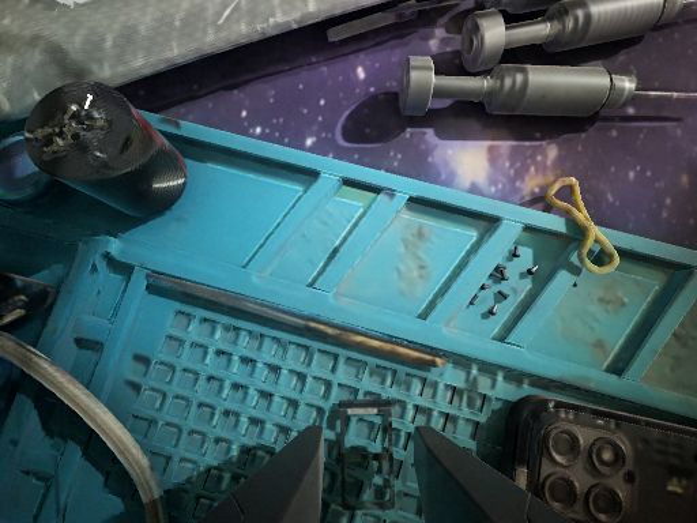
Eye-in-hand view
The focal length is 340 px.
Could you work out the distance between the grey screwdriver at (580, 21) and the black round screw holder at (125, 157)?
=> 14.5 cm.
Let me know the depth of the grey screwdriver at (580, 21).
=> 11.3 cm.
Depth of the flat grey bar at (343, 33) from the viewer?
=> 12.5 cm.
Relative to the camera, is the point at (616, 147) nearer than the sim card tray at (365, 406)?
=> No.
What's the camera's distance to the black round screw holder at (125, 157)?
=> 8.6 cm.
